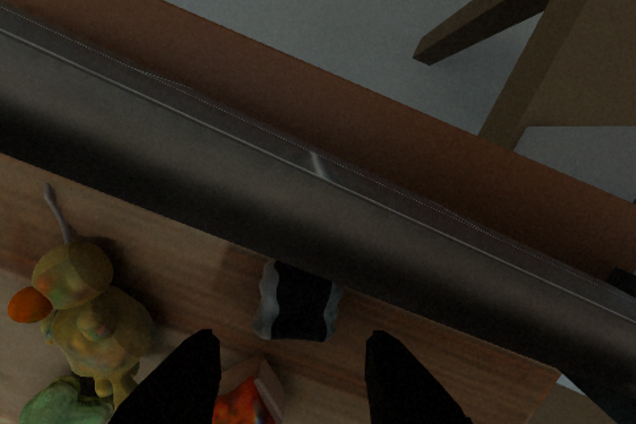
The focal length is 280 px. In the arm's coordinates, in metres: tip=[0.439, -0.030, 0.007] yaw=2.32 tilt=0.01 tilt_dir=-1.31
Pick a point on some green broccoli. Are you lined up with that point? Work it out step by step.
Green broccoli: at (58, 406)
Where the gripper would land: (293, 321)
Offset right in the image ≈ -0.120 m
Offset up in the image ≈ -0.060 m
Image right, in the arm's axes = (cos(yaw), sin(yaw)) = (cos(2.32), sin(2.32)) = (-0.681, 0.732)
Image up, in the arm's axes = (-sin(yaw), cos(yaw)) = (-0.732, -0.681)
Move = offset right × image right + offset up × image up = -0.120 × (-0.681, 0.732) + (-0.060) × (-0.732, -0.681) = (0.126, -0.047) m
New position = tip + move = (0.439, -0.030) + (0.126, -0.047) = (0.565, -0.077) m
Length of the move = √(0.126² + (-0.047)²) = 0.134 m
Lined up (within 0.02 m)? 0.134 ≥ 0.02, so no
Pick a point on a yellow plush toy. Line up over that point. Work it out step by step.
Yellow plush toy: at (73, 281)
Where the gripper would land: (293, 321)
Offset right in the image ≈ -0.096 m
Offset up in the image ≈ 0.013 m
Image right, in the arm's axes = (cos(yaw), sin(yaw)) = (cos(2.32), sin(2.32)) = (-0.681, 0.732)
Image up, in the arm's axes = (-sin(yaw), cos(yaw)) = (-0.732, -0.681)
Move = offset right × image right + offset up × image up = -0.096 × (-0.681, 0.732) + 0.013 × (-0.732, -0.681) = (0.056, -0.079) m
New position = tip + move = (0.439, -0.030) + (0.056, -0.079) = (0.495, -0.109) m
Length of the move = √(0.056² + (-0.079)²) = 0.097 m
Lined up before moving (within 0.02 m)? 0.097 ≥ 0.02, so no
